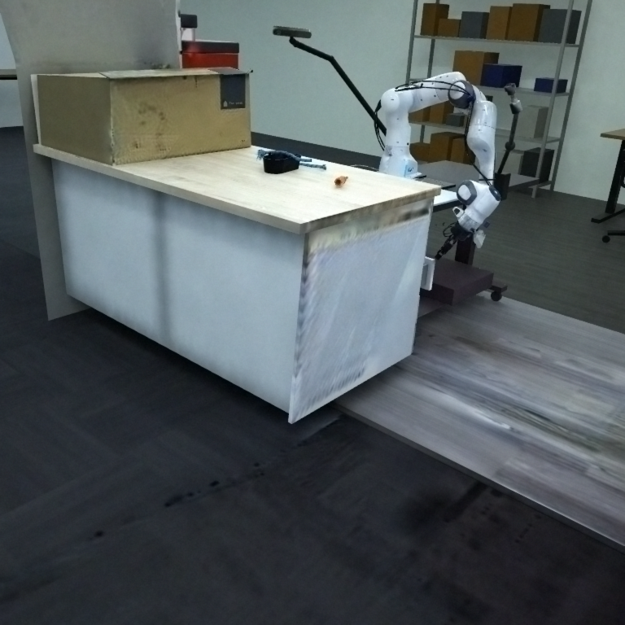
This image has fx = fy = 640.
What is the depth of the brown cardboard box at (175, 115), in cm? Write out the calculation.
Real size: about 91.4 cm
Opposite edges: (40, 121), (250, 112)
Apparent size = sqrt((250 - 40)^2 + (121 - 112)^2) = 210 px
Depth = focal length * real size / apparent size = 640 * 91.4 / 210 = 278.6 cm
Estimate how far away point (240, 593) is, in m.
1.715
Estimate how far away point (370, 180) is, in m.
2.519
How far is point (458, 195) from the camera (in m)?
2.589
